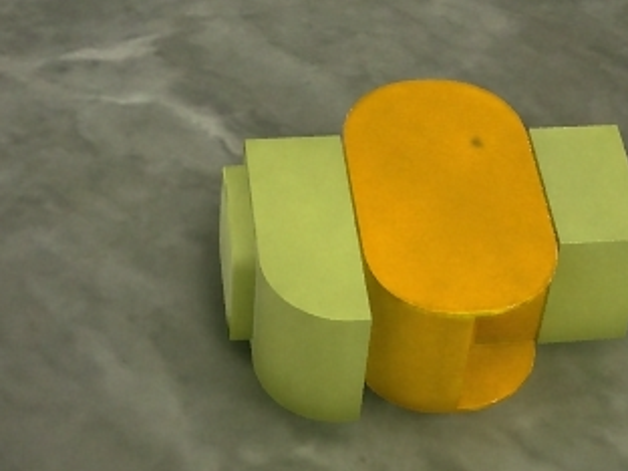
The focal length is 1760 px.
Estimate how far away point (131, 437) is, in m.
0.337
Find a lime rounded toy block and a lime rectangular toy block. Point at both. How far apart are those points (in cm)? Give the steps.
Lime rounded toy block: at (329, 319), depth ≈ 32.3 cm
Lime rectangular toy block: at (606, 256), depth ≈ 34.9 cm
Difference in the image plane ≈ 5.3 cm
Depth difference = 34.9 - 32.3 = 2.6 cm
Straight-line distance = sqrt(difference in the image plane^2 + depth difference^2) = sqrt(5.3^2 + 2.6^2) = 5.9 cm
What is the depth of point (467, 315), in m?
0.328
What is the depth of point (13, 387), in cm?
34.1
